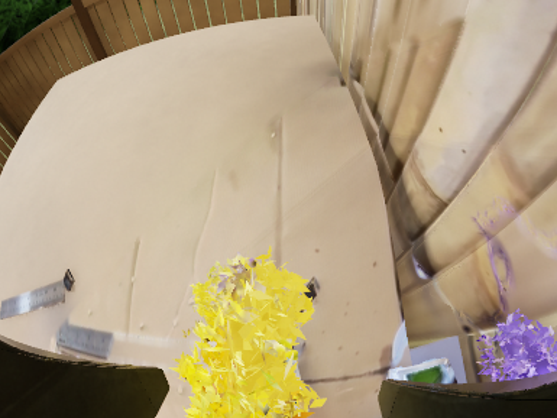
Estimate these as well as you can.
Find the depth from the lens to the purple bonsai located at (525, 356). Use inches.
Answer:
3.1
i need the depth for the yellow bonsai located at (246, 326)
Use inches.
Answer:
2.7
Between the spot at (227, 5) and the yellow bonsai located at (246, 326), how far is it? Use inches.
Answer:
68.5
